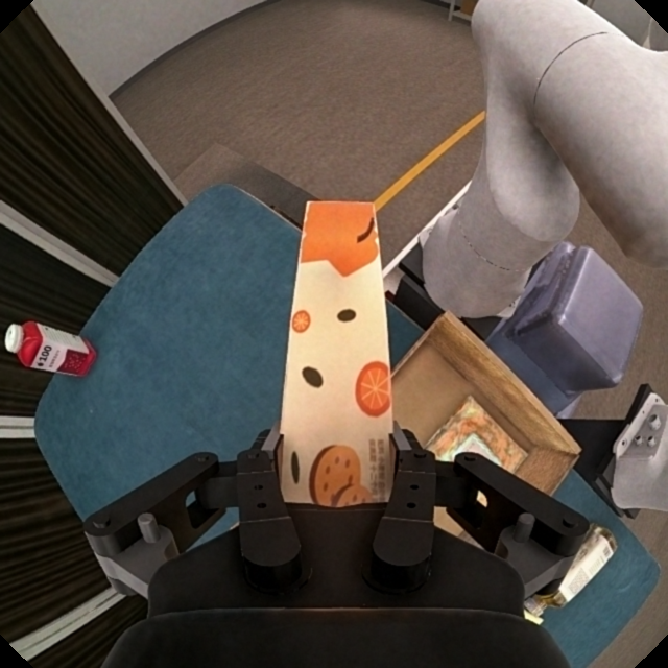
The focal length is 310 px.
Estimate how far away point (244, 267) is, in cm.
47.5
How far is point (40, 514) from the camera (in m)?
0.45
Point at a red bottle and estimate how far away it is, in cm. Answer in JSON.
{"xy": [53, 341], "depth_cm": 35.4}
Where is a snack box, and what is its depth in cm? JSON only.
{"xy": [332, 263], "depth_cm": 18.7}
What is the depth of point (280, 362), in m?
0.44
